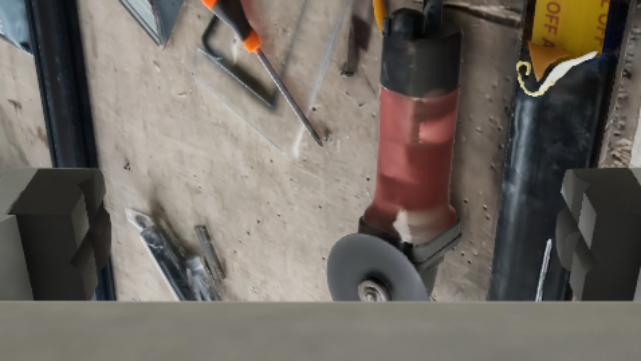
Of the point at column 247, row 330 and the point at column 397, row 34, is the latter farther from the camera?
yes
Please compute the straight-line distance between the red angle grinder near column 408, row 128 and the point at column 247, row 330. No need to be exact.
approximately 0.49 meters
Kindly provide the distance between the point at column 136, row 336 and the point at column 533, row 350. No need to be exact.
approximately 0.04 meters
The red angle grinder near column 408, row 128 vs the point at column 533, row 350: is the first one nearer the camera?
no
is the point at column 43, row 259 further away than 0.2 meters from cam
no
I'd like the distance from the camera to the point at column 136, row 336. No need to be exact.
approximately 0.08 meters
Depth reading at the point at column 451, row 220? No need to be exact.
approximately 0.62 meters
